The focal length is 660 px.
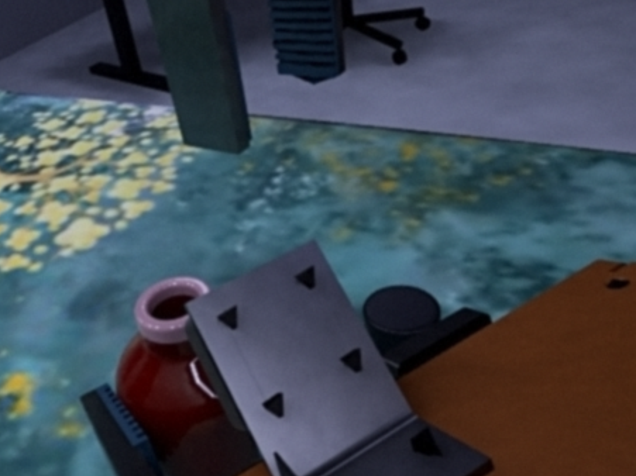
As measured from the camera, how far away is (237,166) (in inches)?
14.15

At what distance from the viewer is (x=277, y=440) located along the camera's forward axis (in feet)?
0.366

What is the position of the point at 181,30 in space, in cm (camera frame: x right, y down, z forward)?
(-4.0, -6.0, 18.5)

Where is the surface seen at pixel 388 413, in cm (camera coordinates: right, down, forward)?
(1.1, 3.0, 12.0)

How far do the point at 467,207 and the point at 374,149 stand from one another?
0.069m

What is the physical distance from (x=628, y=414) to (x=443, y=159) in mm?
236

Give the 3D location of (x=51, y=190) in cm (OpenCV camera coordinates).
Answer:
(-15.5, -2.8, 36.2)

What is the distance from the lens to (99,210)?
0.338 metres

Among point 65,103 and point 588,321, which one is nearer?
point 588,321

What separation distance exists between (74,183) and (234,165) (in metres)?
0.096

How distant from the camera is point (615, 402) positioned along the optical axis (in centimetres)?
11.7

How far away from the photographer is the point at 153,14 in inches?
7.34

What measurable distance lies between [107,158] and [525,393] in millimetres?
318

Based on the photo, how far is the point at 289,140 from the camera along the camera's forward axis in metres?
0.377

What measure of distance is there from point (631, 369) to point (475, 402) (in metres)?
0.024

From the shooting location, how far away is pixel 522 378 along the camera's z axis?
128mm

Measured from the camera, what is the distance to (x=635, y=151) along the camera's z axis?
1.903m

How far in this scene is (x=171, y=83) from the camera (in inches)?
7.85

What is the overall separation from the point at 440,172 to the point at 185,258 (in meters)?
0.127
